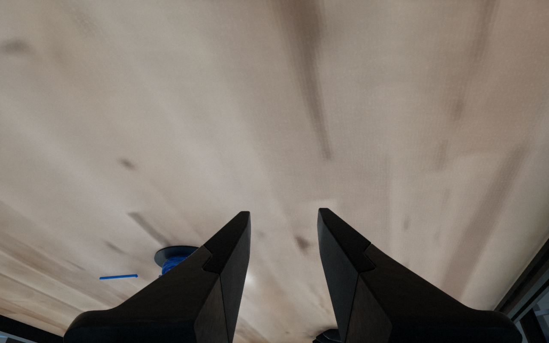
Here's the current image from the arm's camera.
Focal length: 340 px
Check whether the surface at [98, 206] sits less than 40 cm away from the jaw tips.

Yep

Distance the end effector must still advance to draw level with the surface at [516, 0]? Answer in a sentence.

The surface at [516, 0] lies ahead of the gripper tips, along the gripper axis, by 49 mm.

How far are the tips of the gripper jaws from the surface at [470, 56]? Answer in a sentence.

The straight-line distance between the gripper tips and the surface at [470, 56] is 120 mm.

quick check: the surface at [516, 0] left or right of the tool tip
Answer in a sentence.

The surface at [516, 0] is positioned to the gripper's right.

